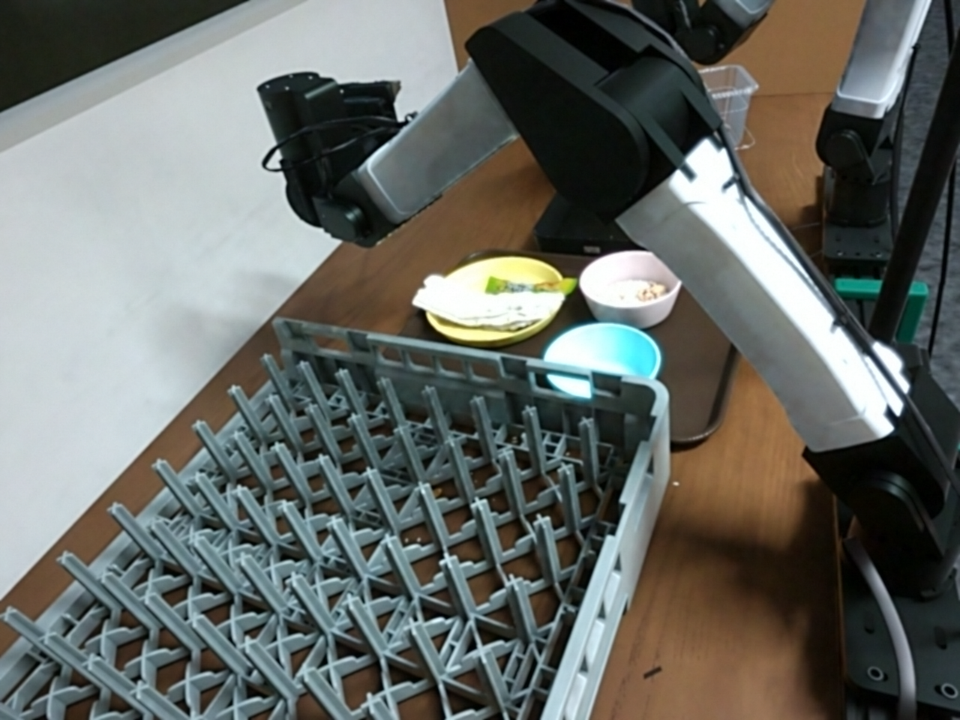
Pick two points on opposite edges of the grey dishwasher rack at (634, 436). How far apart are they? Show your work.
Actual span ≈ 48.0 cm
Edges: (113, 518), (656, 518)
Span in the image = 656 − 113 = 543 px
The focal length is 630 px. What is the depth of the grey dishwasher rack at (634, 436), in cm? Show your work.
Depth = focal length × actual span ÷ span in the image = 630 × 48.0 ÷ 543 = 55.7 cm
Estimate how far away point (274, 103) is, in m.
0.523
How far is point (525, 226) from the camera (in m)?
1.016
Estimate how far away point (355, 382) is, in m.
0.762
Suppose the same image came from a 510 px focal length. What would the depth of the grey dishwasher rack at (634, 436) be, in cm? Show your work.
Depth = focal length × actual span ÷ span in the image = 510 × 48.0 ÷ 543 = 45.1 cm
